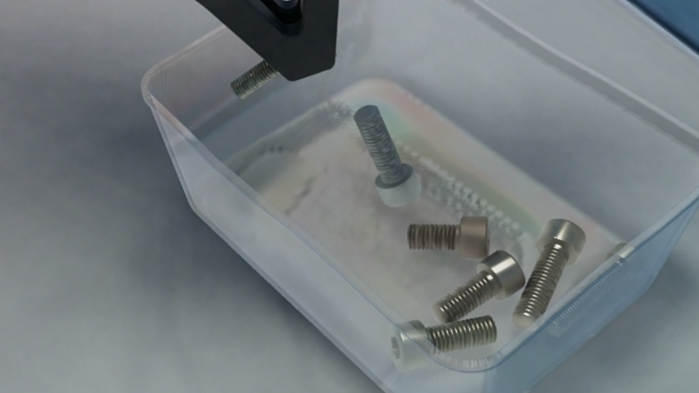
the camera and the spot at <269, 64> more than 20 cm apart?
Answer:
yes
67 cm: is the short bolt @ <496, 268> farther than that from the camera?
Answer:
no
If I'm looking through this camera, how far away is the spot at <22, 19>, in centimetres? Leave out the unit.
Answer:
39.1
How far away does the spot at <332, 376> sit from the point where this was shot, in centimetres? Leave out the unit.
Answer:
27.7
is the spot at <101, 341> behind the spot at <58, 94> depth-wise
Answer:
no
So how far is the short bolt @ <496, 268> from the spot at <332, 376>, in centimetres? Leave out the unit.
Answer:
5.5
Find the distance between the spot at <21, 368> and the camera. (in centimetres) Leave out the unit.
Answer:
27.9
